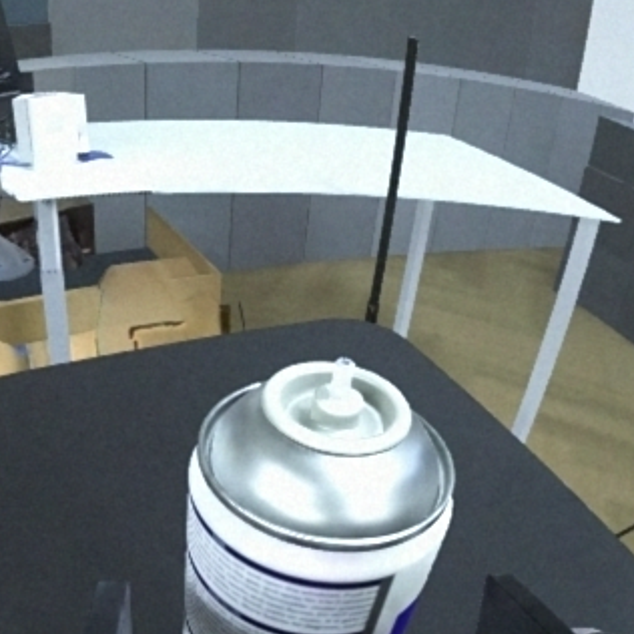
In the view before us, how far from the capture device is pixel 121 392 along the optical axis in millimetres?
439

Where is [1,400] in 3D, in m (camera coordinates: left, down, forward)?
(0.209, 0.050, 0.414)

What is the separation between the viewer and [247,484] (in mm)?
127

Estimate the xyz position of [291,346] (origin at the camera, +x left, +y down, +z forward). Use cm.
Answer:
(1.9, 2.3, 52.4)

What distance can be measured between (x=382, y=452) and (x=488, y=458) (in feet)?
1.075

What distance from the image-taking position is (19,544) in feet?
1.005

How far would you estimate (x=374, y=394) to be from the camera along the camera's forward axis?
0.485 ft

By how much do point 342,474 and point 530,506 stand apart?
31.2cm

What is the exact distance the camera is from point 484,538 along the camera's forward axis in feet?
1.197

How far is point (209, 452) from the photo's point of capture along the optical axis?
0.470 feet

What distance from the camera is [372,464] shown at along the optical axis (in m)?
0.127

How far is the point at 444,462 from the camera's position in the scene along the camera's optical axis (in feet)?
0.485

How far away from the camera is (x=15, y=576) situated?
28.8cm

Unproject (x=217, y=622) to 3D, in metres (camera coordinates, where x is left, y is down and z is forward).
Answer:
(0.021, 0.068, 0.139)
